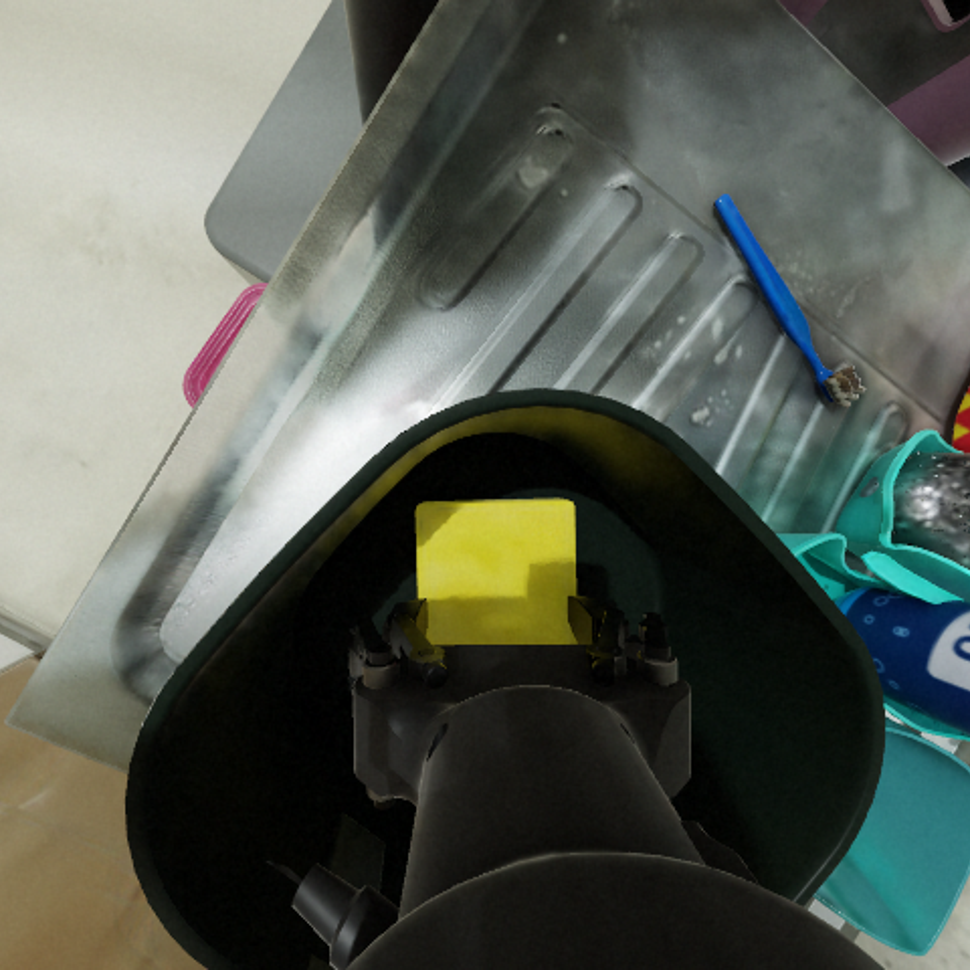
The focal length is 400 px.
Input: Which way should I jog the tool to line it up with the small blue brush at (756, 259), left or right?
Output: right
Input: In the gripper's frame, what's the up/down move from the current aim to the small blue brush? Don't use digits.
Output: up by two hundred two millimetres
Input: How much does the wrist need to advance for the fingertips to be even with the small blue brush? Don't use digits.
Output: twenty-two millimetres
